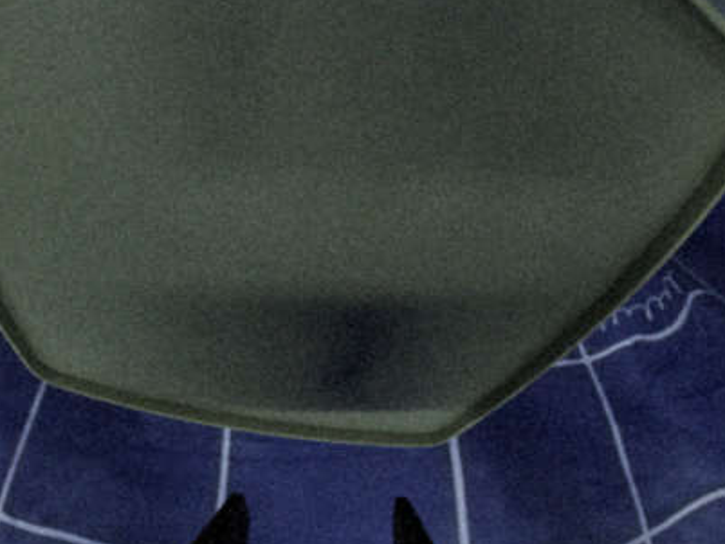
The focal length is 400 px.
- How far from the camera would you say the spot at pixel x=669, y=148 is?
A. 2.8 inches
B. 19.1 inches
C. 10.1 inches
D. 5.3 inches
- A
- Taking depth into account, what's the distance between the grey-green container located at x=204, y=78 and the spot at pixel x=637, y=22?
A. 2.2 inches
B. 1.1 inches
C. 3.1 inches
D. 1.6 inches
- C
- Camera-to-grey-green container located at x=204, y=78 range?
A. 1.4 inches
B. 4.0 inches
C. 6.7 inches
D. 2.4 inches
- D
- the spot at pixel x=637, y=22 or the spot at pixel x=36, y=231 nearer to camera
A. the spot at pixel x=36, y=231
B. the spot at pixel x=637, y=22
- B
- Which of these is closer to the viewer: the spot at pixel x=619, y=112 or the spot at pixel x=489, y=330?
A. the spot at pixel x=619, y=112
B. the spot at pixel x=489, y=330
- A
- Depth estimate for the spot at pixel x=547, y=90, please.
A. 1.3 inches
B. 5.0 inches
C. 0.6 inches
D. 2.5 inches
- D
